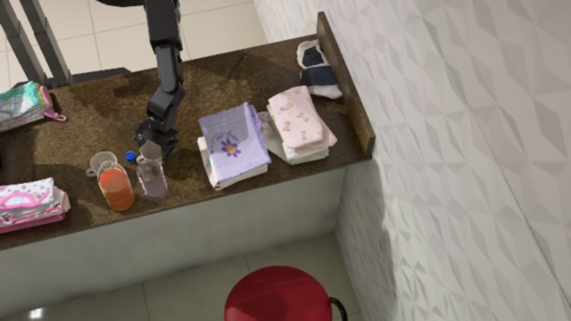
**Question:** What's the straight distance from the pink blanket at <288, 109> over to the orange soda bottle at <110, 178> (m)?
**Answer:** Approximately 0.57 m

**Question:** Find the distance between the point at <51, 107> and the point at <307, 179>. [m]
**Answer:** Approximately 0.93 m

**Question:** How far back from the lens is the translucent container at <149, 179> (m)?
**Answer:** Approximately 2.04 m

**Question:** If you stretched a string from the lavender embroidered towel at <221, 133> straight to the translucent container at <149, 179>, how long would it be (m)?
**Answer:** Approximately 0.26 m

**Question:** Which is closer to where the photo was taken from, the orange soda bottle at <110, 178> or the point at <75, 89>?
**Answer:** The orange soda bottle at <110, 178>

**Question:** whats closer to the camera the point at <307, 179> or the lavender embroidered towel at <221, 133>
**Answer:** The lavender embroidered towel at <221, 133>

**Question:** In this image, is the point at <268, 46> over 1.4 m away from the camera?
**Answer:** Yes

